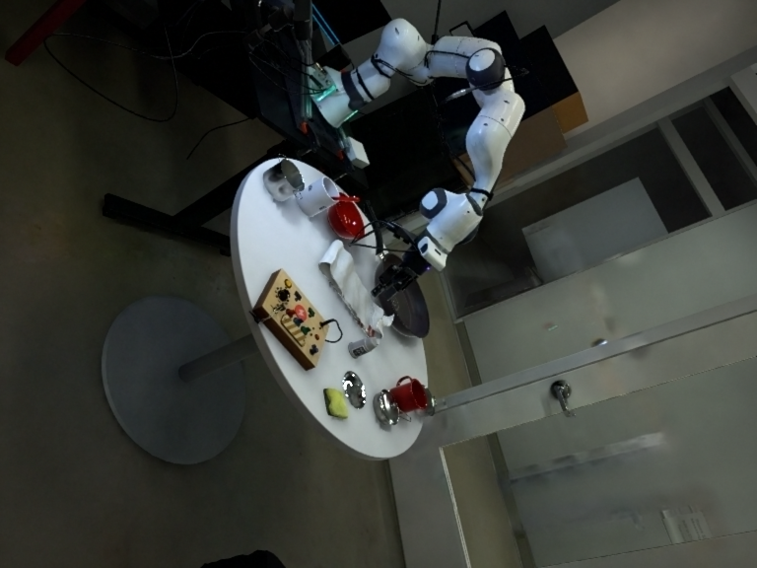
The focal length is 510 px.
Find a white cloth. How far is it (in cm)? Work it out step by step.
Pixel: (354, 291)
Opposite edges: (326, 250), (382, 328)
Apparent span = sqrt((382 - 326)^2 + (328 - 250)^2) = 96 px
True span: about 28.3 cm
Distance = focal length * true span / apparent span = 510 * 28.3 / 96 = 150.3 cm
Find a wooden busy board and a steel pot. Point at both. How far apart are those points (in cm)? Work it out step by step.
Wooden busy board: pixel (282, 320), depth: about 109.4 cm
Steel pot: pixel (288, 175), depth: about 137.9 cm
Difference in the image plane: about 37.8 cm
Depth difference = 137.9 - 109.4 = 28.5 cm
Total distance = sqrt(difference in the image plane^2 + depth difference^2) = sqrt(37.8^2 + 28.5^2) = 47.3 cm
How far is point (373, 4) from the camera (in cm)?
172.0
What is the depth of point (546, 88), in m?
2.422
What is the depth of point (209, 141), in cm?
249.0
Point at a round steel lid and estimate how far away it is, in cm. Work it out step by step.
Pixel: (388, 411)
Opposite edges: (383, 389), (395, 424)
Apparent span = sqrt((395 - 383)^2 + (424 - 389)^2) = 37 px
True span: about 9.8 cm
Distance = focal length * true span / apparent span = 510 * 9.8 / 37 = 135.1 cm
